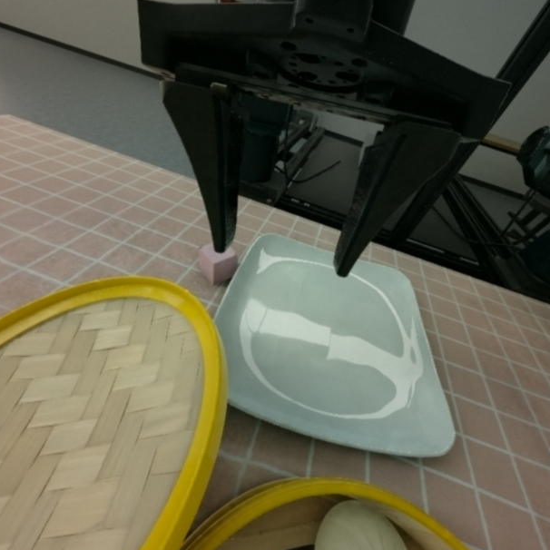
The distance from the camera to the rectangular plate near x=355, y=358 is twenty-four centimetres.
Between the spot at pixel x=371, y=190 and the spot at pixel x=32, y=400, the one that comes first in depth is the spot at pixel x=371, y=190.
Straight-line distance, the rectangular plate near x=355, y=358 to the spot at pixel x=32, y=400: twenty-seven centimetres.
Measured from the camera, the spot at pixel x=16, y=139 is forty-three centimetres away.
The distance from the camera to the spot at pixel x=125, y=408 exceeds that to the spot at pixel x=89, y=509 by four centimetres.
